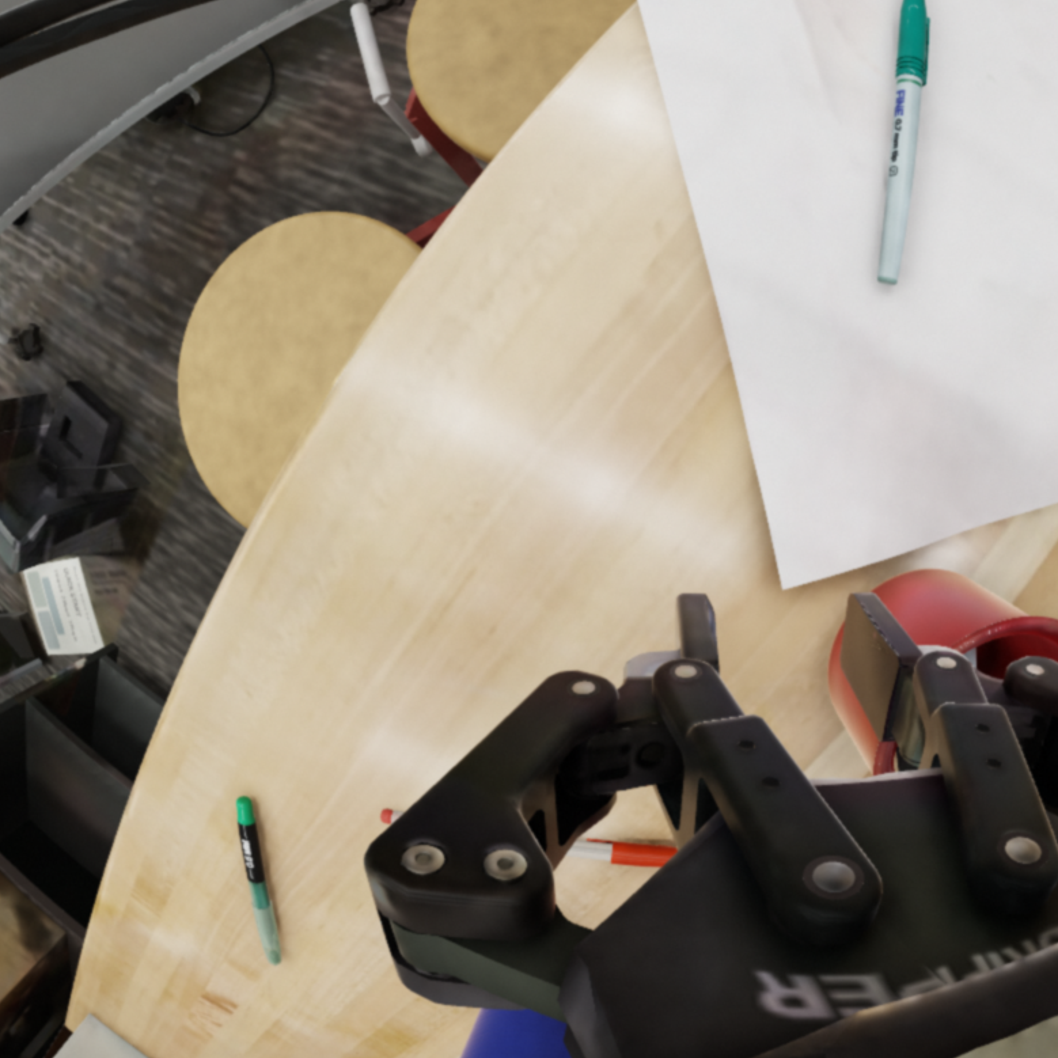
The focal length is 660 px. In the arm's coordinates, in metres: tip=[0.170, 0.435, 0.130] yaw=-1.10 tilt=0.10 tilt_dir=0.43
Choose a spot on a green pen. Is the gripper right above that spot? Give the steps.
Green pen: at (260, 899)
Where the gripper would land: (730, 545)
Offset right in the picture: about -0.238 m
Offset up in the picture: about -0.210 m
Picture right, in the arm's axes = (cos(yaw), sin(yaw)) = (cos(-1.10), sin(-1.10)) = (0.454, -0.891)
Picture up, in the arm's axes = (-sin(yaw), cos(yaw)) = (0.891, 0.454)
Move = offset right * picture right + offset up * picture up = -0.238 * (0.454, -0.891) + (-0.210) * (0.891, 0.454) = (-0.295, 0.117) m
New position = tip + move = (0.170, 0.435) + (-0.295, 0.117) = (-0.125, 0.552) m
Distance to move = sqrt((-0.295)^2 + 0.117^2) = 0.317 m
Lined up (within 0.02 m)? 0.317 >= 0.02, so no
